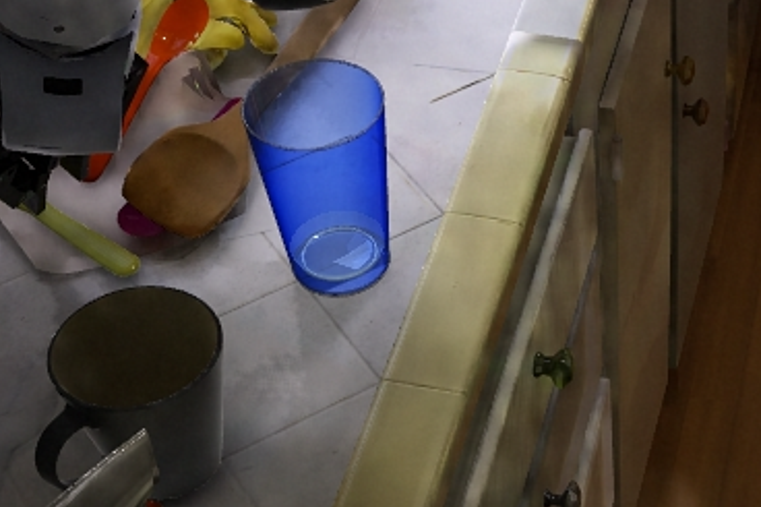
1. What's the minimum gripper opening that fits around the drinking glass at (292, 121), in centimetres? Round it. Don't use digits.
Eight centimetres.
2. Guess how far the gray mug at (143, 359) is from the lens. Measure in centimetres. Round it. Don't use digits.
One hundred eight centimetres.
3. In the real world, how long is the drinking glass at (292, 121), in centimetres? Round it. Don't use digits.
Fifteen centimetres.
